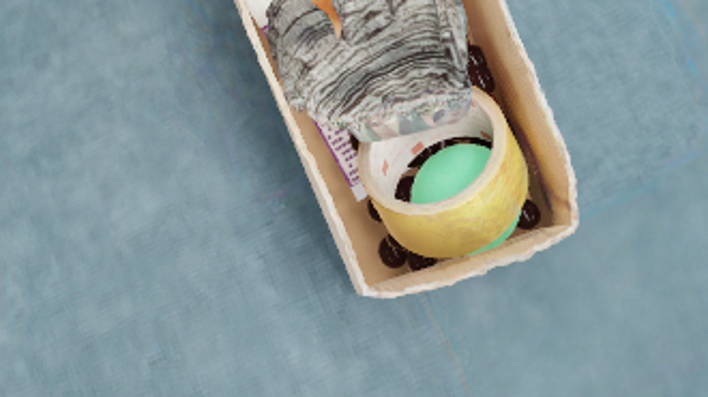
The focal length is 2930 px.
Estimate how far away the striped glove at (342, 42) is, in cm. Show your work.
Real span ≈ 11.7 cm
Opposite edges: (274, 62), (463, 8)
Apparent span = sqrt((463 - 274)^2 + (62 - 8)^2) = 197 px
Depth = focal length * real span / apparent span = 2930 * 11.7 / 197 = 174.0 cm
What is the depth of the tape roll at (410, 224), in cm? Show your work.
Real span ≈ 8.8 cm
Opposite edges: (379, 216), (517, 146)
Apparent span = sqrt((517 - 379)^2 + (216 - 146)^2) = 155 px
Depth = focal length * real span / apparent span = 2930 * 8.8 / 155 = 166.3 cm
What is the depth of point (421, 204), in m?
1.642
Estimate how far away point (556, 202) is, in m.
1.659
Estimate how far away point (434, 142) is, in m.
1.720
